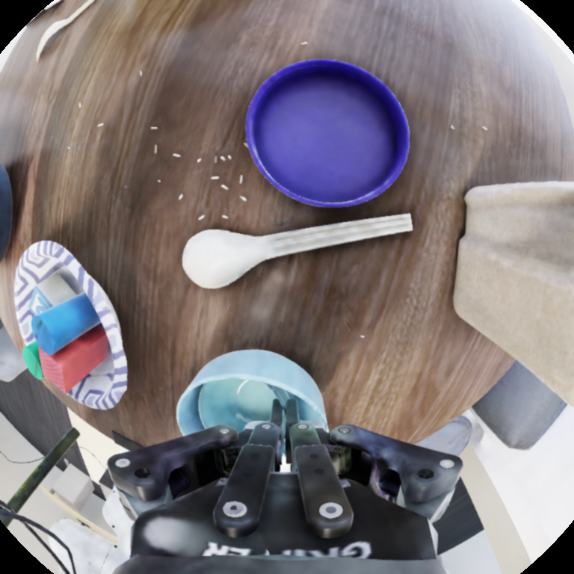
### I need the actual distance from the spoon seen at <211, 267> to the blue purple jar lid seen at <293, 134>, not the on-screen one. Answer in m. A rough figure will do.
Straight line: 0.09 m.

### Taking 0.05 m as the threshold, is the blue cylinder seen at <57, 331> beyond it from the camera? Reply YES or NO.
YES.

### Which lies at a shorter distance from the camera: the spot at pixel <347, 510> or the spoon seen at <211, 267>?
The spot at pixel <347, 510> is nearer.

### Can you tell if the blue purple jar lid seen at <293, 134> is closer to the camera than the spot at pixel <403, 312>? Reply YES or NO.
YES.

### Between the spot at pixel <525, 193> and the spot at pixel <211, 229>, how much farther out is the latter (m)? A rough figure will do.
0.07 m behind.

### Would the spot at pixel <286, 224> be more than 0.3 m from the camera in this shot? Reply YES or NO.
NO.

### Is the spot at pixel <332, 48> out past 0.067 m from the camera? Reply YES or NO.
YES.

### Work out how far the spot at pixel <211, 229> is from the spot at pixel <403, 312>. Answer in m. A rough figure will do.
My estimate is 0.14 m.

